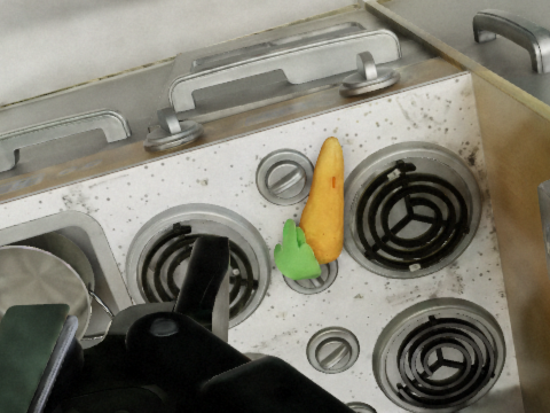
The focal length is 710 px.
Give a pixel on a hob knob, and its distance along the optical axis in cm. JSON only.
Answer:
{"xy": [339, 352], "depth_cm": 69.4}

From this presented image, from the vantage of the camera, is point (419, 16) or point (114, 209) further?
point (419, 16)

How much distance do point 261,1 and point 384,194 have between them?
0.60 m

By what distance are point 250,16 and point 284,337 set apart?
61.4 centimetres

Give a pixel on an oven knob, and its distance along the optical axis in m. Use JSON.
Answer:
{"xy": [363, 64], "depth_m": 0.643}

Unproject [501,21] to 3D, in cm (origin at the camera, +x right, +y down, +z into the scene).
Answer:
(20.2, -16.5, 63.6)

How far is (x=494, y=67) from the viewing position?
2.074ft

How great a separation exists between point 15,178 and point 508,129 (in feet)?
1.55

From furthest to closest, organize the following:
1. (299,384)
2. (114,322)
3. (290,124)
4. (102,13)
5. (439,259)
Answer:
(102,13), (439,259), (290,124), (114,322), (299,384)

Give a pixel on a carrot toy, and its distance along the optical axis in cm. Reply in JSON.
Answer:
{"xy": [297, 248], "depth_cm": 63.1}

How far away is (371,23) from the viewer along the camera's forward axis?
3.184 ft

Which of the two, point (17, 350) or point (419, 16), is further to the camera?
point (419, 16)

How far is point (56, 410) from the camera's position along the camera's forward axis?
105mm

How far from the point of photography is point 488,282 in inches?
27.43

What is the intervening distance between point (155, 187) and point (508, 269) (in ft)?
1.10

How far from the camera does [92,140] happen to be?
785 mm

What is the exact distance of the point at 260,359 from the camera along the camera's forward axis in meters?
0.10

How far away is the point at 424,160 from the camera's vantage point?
0.64m

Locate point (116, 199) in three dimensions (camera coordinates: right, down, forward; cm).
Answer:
(-14.2, -0.7, 63.8)

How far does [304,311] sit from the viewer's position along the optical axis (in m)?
0.69
